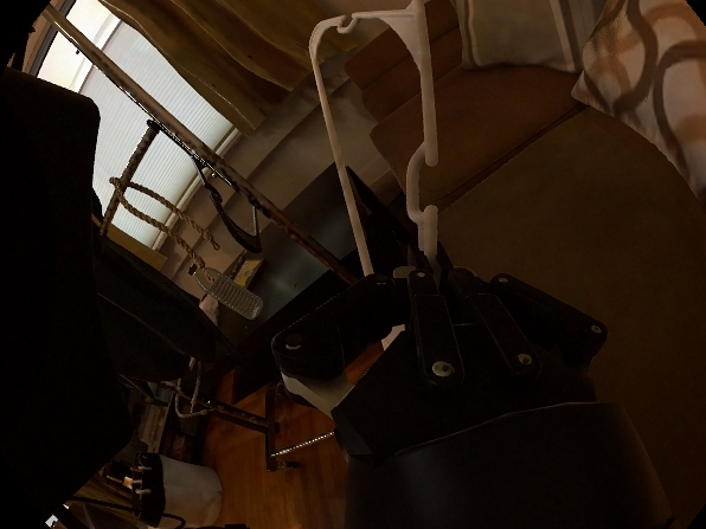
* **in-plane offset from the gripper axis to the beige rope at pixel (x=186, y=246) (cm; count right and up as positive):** (-33.5, -9.4)
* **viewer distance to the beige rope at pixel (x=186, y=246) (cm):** 40.5
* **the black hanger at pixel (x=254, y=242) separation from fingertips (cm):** 20.1
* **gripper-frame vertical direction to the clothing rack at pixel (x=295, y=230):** down
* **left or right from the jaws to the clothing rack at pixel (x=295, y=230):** left
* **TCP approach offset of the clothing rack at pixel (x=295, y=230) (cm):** 27.3
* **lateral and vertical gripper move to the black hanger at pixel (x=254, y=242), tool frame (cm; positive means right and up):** (-15.7, -4.4)
